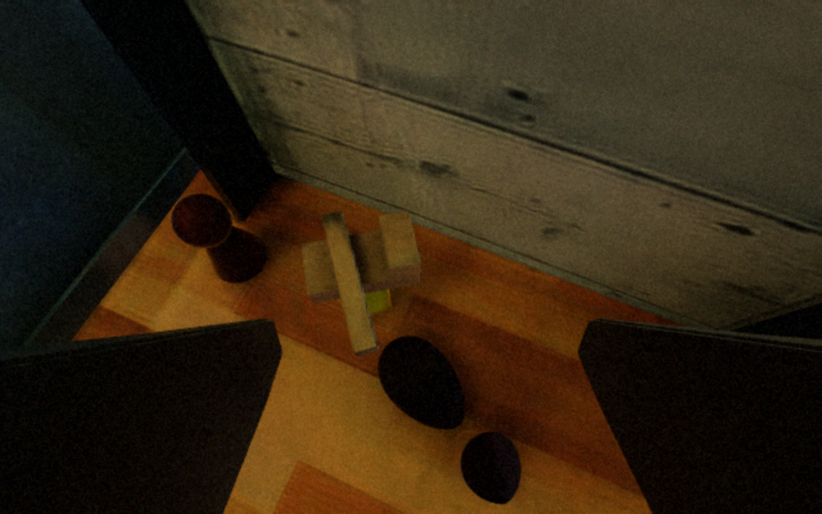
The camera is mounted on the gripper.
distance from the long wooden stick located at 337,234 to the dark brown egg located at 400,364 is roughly 3 inches
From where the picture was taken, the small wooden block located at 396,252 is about 7 inches away.
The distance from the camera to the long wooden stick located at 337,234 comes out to 8 inches.
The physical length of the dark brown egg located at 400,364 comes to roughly 2 inches.
